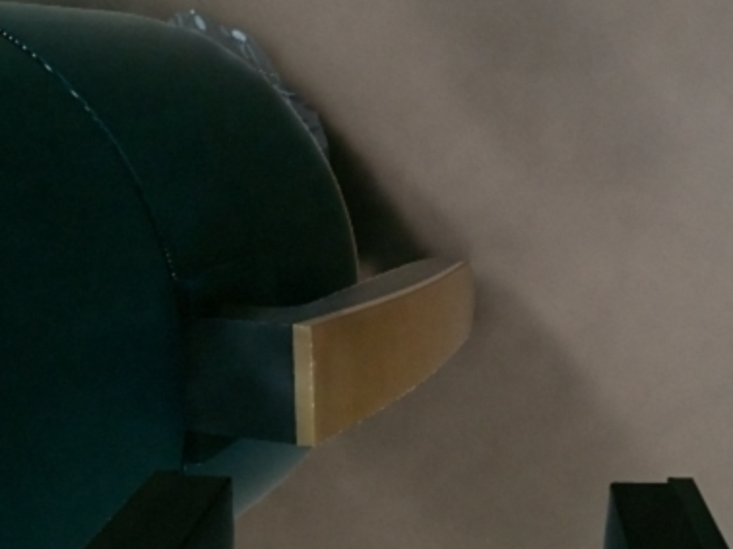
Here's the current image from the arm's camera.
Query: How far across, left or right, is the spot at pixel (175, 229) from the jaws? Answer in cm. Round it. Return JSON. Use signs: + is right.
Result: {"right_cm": -8}
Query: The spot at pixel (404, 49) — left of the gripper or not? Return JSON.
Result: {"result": true}
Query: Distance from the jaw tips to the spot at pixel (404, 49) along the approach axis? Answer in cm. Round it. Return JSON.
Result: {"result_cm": 21}
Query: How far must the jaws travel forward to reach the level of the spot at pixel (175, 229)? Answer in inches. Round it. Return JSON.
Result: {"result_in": 3}
